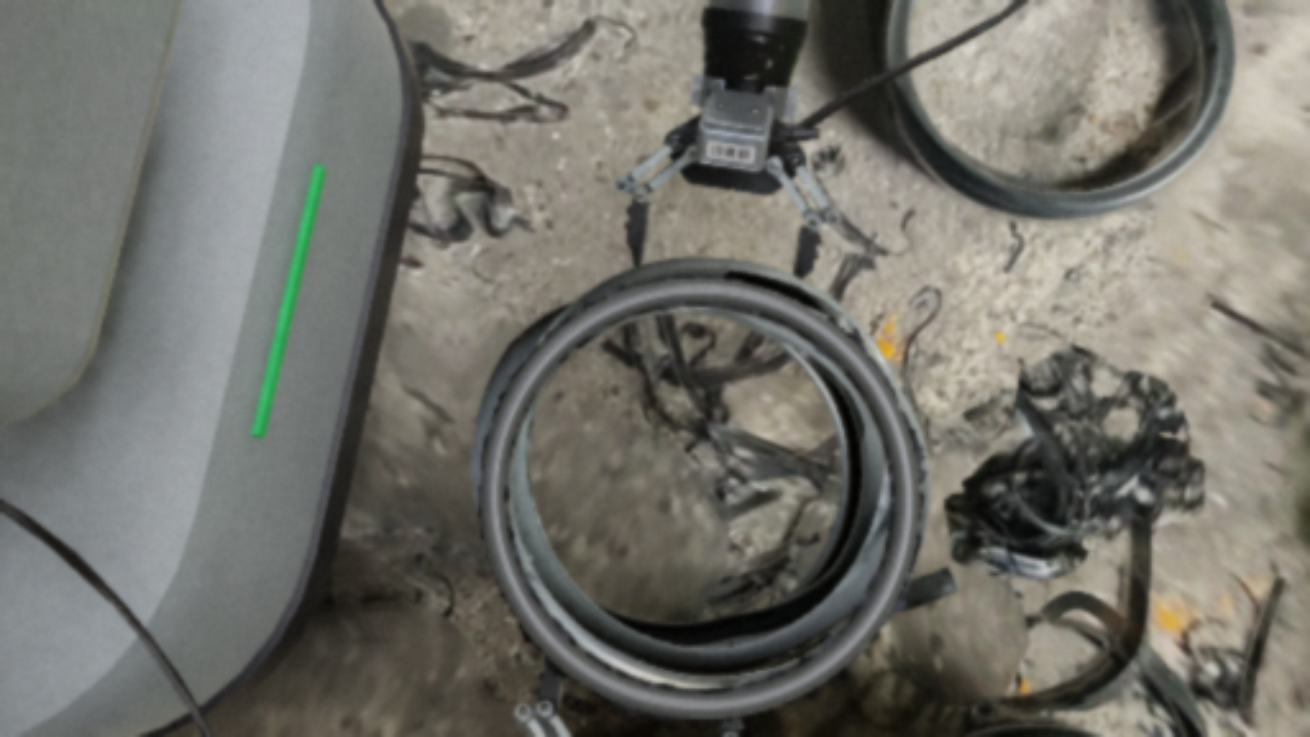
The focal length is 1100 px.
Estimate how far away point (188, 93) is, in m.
0.598
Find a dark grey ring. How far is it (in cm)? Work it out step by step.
Pixel: (574, 658)
Edges: (678, 718), (723, 279)
Size in the image = sqrt((723 - 678)^2 + (718 - 279)^2) = 441 px
True size: about 25.0 cm
Depth = focal length * true size / size in the image = 1100 * 25.0 / 441 = 62.4 cm
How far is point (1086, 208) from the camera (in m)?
0.815
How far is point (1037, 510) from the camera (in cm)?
78.8
